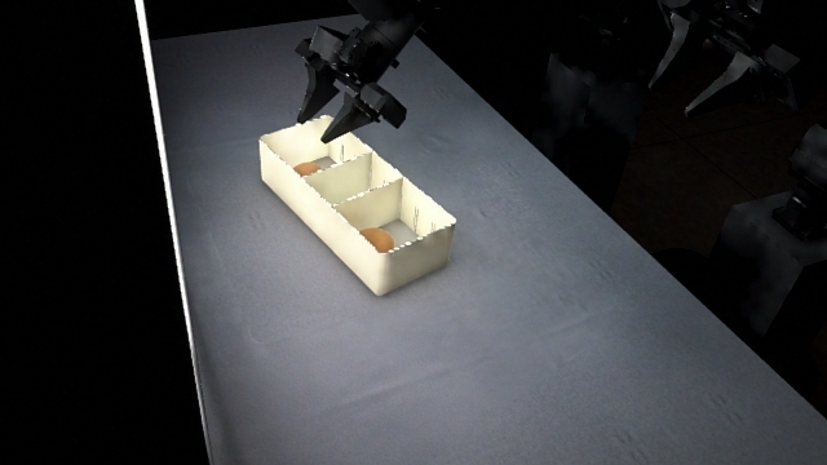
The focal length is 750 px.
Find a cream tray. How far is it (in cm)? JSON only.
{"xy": [423, 251], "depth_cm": 89.6}
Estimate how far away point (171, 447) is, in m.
0.521
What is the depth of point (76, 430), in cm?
51.3
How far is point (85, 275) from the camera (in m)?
0.415
